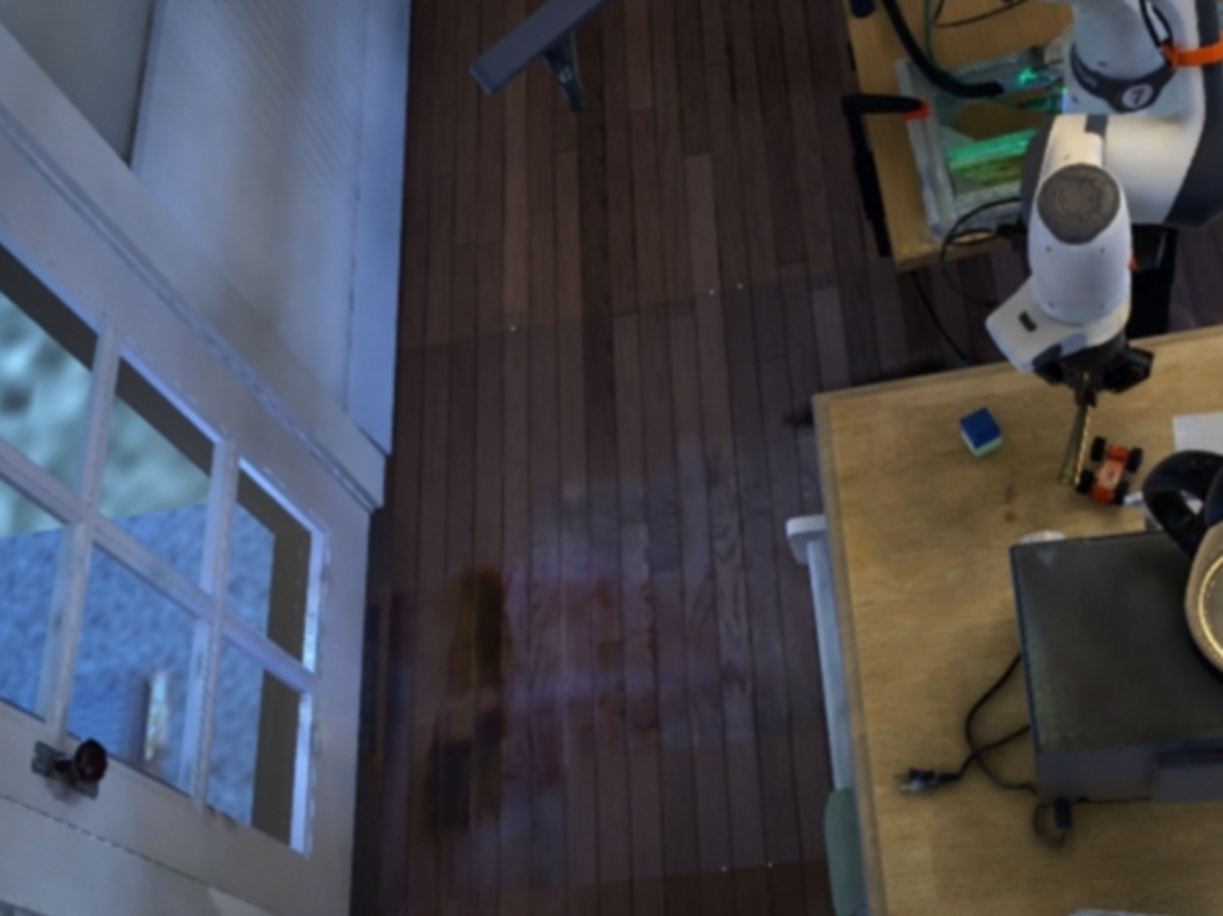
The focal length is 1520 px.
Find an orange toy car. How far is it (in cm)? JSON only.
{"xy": [1113, 477], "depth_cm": 163.7}
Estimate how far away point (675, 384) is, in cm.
294.5
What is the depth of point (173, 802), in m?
2.132
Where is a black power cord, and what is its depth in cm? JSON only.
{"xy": [926, 780], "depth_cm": 154.3}
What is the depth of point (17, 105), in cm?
198.2
